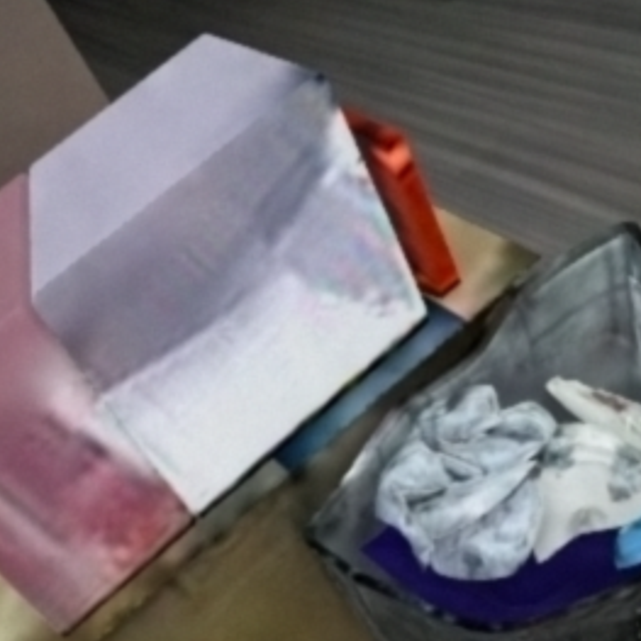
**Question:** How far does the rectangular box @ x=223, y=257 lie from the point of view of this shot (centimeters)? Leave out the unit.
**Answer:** 88.3

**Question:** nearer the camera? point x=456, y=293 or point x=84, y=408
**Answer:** point x=84, y=408

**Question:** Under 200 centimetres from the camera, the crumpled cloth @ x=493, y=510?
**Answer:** Yes

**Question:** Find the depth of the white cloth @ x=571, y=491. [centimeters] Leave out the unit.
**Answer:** 95.6

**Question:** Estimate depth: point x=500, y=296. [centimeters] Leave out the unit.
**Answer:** 106.1

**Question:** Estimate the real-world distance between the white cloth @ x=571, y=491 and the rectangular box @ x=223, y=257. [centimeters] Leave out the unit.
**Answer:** 35.5

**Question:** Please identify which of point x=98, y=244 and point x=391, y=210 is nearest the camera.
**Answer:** point x=98, y=244

